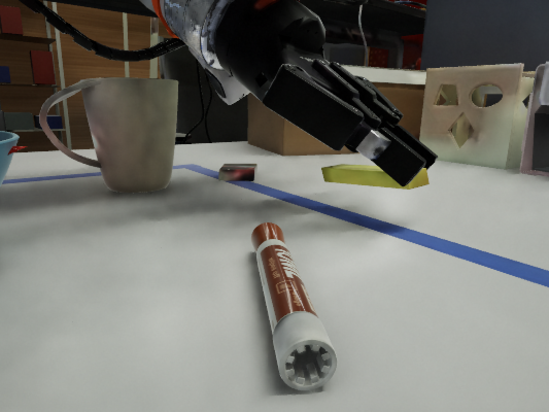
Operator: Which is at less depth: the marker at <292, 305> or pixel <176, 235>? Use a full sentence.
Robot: Looking at the marker at <292, 305> and pixel <176, 235>, the camera sits closer to the marker at <292, 305>.
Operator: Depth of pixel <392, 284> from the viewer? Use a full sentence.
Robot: By my estimate, pixel <392, 284> is 196 mm from the camera.
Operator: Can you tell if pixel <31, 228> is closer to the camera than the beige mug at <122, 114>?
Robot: Yes.
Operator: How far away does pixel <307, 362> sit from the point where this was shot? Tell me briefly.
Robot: The picture puts pixel <307, 362> at a depth of 128 mm.
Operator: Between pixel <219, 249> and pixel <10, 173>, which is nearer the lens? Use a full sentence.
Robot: Checking pixel <10, 173> against pixel <219, 249>, the one with less depth is pixel <219, 249>.
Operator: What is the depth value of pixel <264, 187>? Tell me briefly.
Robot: The range from the camera to pixel <264, 187> is 409 mm.
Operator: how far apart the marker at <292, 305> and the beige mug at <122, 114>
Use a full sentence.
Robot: The distance of the marker at <292, 305> from the beige mug at <122, 114> is about 271 mm.
